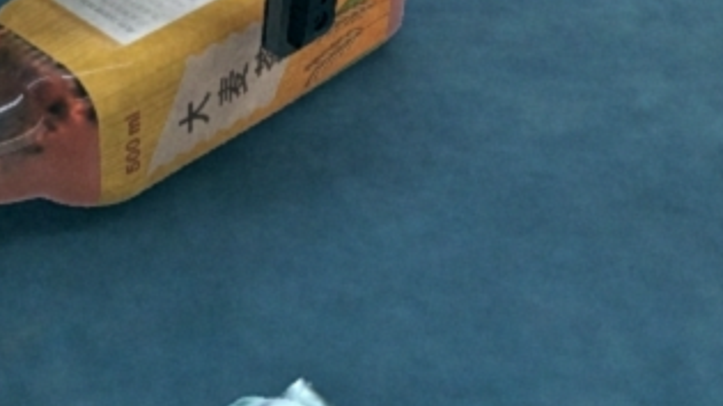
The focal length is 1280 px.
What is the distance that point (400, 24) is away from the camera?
1.625ft

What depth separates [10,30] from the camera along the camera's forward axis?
0.389m

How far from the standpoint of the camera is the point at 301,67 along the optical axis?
0.451m

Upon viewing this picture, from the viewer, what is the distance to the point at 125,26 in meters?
0.394

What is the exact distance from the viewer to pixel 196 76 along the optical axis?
0.405 m

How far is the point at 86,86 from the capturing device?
0.378 m

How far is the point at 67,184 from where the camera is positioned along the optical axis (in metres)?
0.394

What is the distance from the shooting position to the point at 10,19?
39.3 cm

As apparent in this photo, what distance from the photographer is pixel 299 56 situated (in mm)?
446
